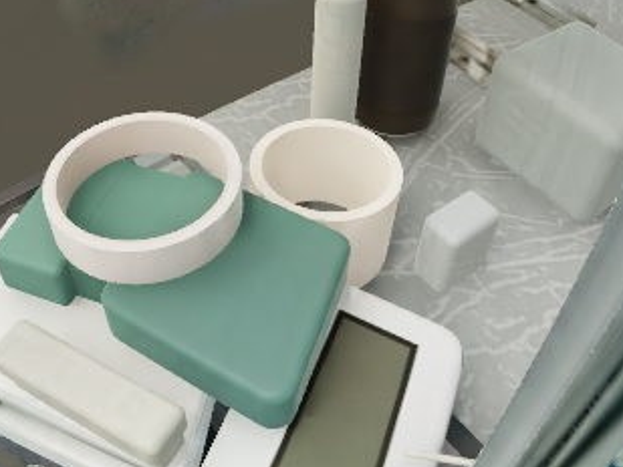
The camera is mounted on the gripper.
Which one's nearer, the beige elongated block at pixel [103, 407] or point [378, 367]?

The beige elongated block at pixel [103, 407]

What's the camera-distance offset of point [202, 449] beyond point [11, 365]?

52 millimetres

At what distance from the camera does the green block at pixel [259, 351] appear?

286 millimetres

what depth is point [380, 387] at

314 millimetres

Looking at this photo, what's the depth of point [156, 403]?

268 millimetres

